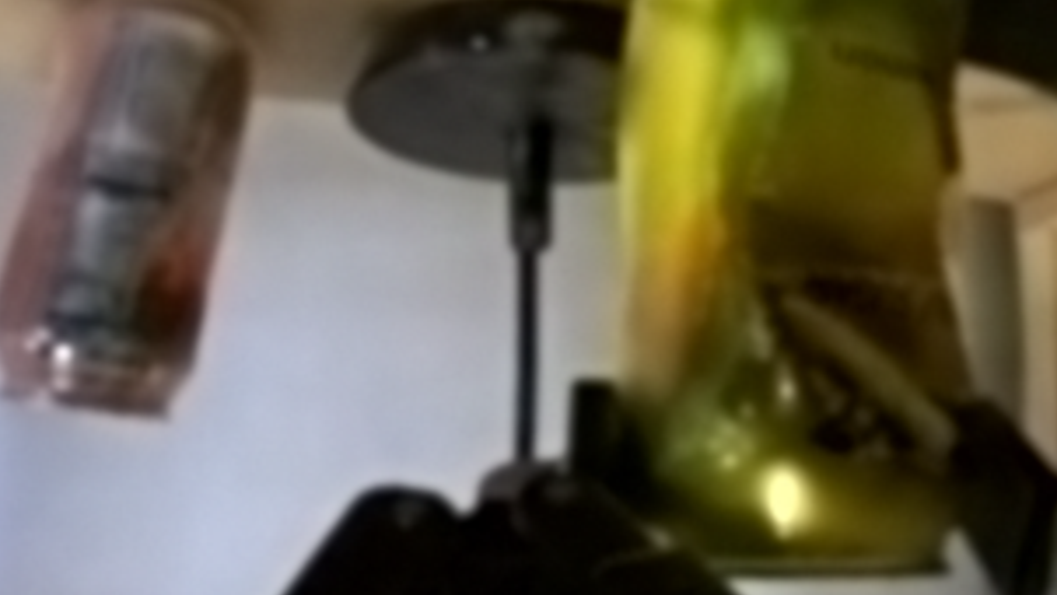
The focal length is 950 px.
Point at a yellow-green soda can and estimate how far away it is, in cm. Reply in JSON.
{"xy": [729, 362], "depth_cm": 12.8}
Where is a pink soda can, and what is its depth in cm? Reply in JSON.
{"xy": [145, 54], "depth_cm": 22.4}
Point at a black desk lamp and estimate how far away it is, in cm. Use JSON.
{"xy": [453, 110], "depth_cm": 28.4}
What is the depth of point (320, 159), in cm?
64.2
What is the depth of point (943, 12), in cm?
14.3
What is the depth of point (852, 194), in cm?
13.4
